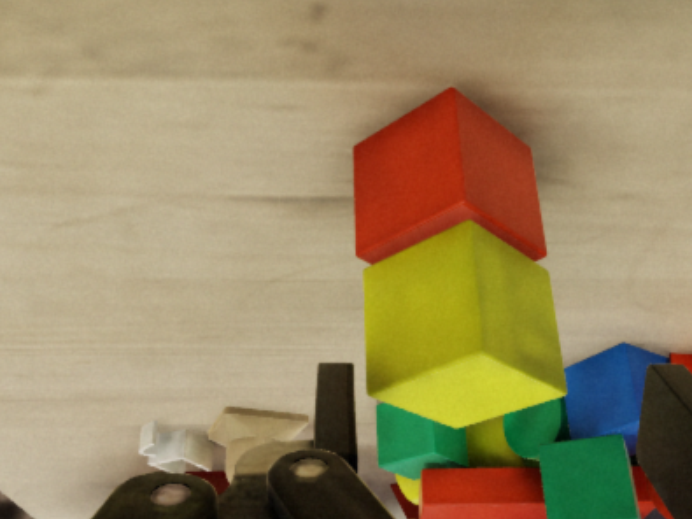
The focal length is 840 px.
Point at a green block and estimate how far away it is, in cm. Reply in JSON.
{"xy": [607, 502], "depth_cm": 27.6}
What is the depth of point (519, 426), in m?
0.316
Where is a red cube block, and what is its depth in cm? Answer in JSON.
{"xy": [409, 183], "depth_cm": 17.3}
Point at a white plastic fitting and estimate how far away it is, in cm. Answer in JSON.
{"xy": [160, 444], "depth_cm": 35.7}
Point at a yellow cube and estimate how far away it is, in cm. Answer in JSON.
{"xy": [487, 339], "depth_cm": 15.3}
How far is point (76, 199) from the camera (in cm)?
20.7
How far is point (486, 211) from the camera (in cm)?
16.5
